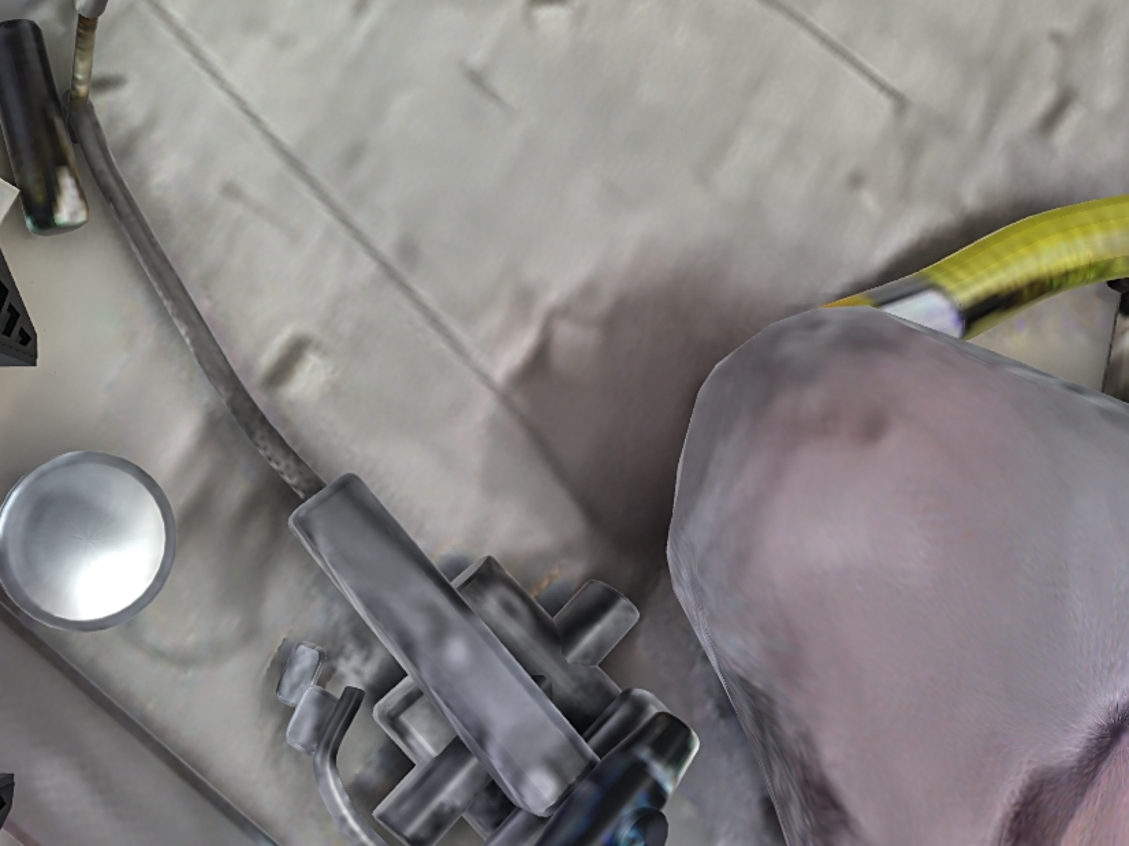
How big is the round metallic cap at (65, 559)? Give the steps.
Real span ≈ 3.1 cm
Endpoints: (19, 607), (150, 475)
Span in the image = √((150 − 19)² + (607 − 475)²) = 186 px
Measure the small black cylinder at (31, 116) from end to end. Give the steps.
Real span ≈ 4.5 cm
Endpoints: (7, 20), (62, 233)
Span in the image = √((62 − 7)² + (233 − 20)²) = 220 px
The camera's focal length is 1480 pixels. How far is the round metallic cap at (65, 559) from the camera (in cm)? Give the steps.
Distance = focal length × real span ÷ span in the image = 1480 × 3.1 ÷ 186 = 24.7 cm
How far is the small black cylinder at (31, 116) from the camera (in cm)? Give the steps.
Distance = focal length × real span ÷ span in the image = 1480 × 4.5 ÷ 220 = 30.3 cm
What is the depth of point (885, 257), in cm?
36.1
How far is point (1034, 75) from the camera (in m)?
0.380
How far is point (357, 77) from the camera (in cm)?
33.3
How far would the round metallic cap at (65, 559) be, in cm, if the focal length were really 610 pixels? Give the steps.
Distance = focal length × real span ÷ span in the image = 610 × 3.1 ÷ 186 = 10.2 cm
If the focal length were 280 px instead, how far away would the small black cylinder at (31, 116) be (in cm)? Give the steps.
Distance = focal length × real span ÷ span in the image = 280 × 4.5 ÷ 220 = 5.7 cm
